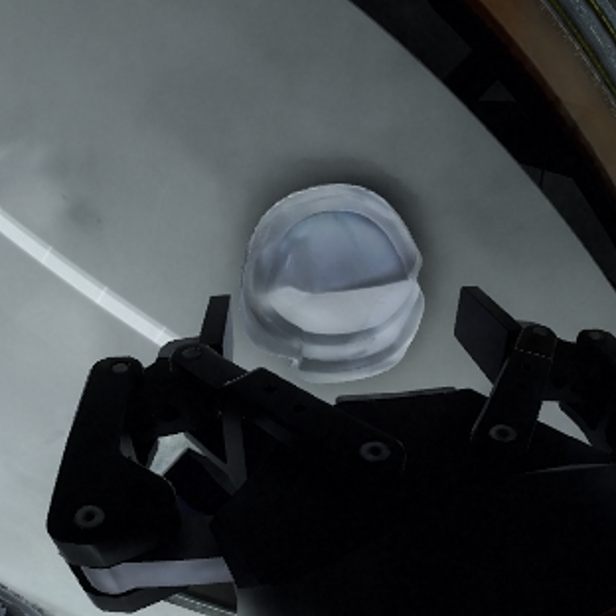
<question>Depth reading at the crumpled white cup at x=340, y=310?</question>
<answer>approx. 196 mm</answer>
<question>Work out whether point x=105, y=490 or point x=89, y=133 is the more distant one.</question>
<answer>point x=89, y=133</answer>
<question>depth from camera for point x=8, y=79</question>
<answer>approx. 146 mm</answer>
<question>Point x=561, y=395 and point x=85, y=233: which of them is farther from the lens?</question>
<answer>point x=85, y=233</answer>
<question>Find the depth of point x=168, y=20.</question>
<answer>approx. 147 mm</answer>
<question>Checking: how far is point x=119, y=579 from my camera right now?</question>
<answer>approx. 65 mm</answer>
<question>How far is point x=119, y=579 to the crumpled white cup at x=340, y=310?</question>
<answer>approx. 147 mm</answer>
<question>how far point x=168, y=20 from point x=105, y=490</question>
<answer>approx. 168 mm</answer>
